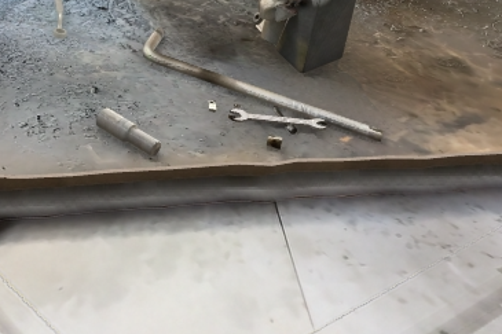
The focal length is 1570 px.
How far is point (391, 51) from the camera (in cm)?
198.7
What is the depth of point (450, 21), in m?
2.103
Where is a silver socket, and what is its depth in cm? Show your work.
Position in the image: (110, 125)
Endpoints: (97, 114), (159, 151)
Size in the image = √((159 - 97)² + (151 - 114)²) = 72 px
True size ≈ 7.9 cm
Distance from the camera = focal length · true size / size in the image = 1570 · 7.9 / 72 = 172.3 cm
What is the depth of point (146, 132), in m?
1.690
